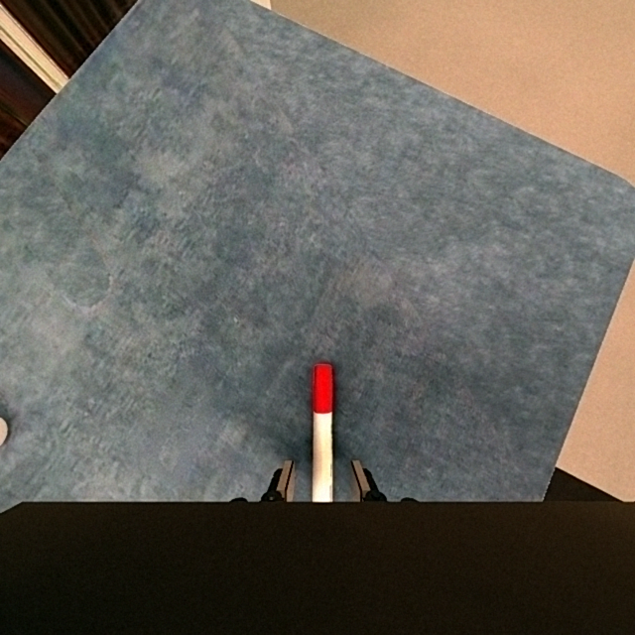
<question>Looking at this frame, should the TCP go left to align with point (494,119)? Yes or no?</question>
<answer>no</answer>
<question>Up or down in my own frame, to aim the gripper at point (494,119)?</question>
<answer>Move the gripper up.</answer>
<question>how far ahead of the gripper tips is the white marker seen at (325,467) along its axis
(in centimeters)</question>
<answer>It's 0.5 centimeters.</answer>
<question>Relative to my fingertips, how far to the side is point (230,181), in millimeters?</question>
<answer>From here, 90 millimeters to the left.</answer>
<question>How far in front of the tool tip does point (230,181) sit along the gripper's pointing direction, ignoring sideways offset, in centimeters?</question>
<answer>About 1.7 centimeters.</answer>
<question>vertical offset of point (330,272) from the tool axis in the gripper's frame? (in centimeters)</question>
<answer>Shift 16.8 centimeters up.</answer>
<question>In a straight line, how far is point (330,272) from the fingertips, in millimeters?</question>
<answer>Looks like 169 millimeters.</answer>
